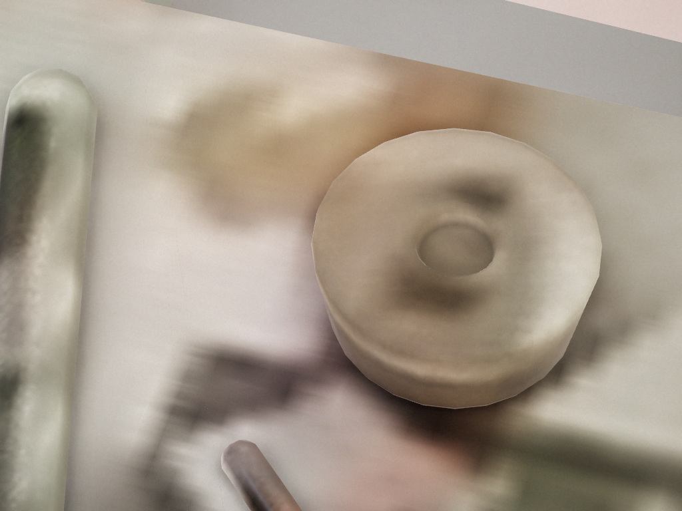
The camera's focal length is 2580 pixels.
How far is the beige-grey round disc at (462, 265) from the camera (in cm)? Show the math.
True size ≈ 6.3 cm
Opposite edges: (325, 308), (597, 223)
Size in the image = √((597 - 325)² + (308 - 223)²) = 285 px
Distance from the camera = focal length × true size / size in the image = 2580 × 6.3 / 285 = 57.0 cm
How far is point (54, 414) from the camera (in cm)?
55.1
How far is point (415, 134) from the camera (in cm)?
57.7
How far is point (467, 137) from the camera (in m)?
0.58
